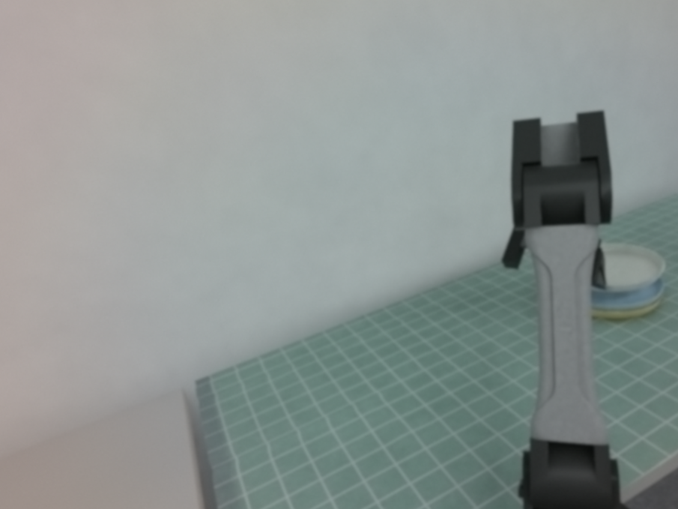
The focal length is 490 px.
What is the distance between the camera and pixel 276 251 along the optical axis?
948 mm

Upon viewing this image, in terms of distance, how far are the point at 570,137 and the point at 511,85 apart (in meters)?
0.610

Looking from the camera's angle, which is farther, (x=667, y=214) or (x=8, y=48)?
(x=667, y=214)

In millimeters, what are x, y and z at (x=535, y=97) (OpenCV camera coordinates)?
(446, -357, 1075)

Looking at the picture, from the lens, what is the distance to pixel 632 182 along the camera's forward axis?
126.8cm

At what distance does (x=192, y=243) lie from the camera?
2.915ft

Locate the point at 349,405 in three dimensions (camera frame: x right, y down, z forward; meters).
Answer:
(0.019, 0.242, 0.785)

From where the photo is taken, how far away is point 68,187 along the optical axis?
2.621 feet

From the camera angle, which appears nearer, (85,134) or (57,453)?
(85,134)

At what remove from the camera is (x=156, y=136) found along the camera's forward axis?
823mm

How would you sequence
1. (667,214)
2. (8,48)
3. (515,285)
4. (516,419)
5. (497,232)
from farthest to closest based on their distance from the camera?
(667,214) → (497,232) → (515,285) → (8,48) → (516,419)

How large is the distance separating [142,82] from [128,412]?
1.843 ft

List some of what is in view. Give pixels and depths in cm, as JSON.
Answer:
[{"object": "white plate", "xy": [631, 264], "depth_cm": 90.7}]

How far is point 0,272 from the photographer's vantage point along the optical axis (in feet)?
2.617

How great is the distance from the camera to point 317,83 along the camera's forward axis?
0.892 m

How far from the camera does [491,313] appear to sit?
955 mm

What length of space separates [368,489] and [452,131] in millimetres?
713

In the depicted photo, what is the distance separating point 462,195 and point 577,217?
0.639m
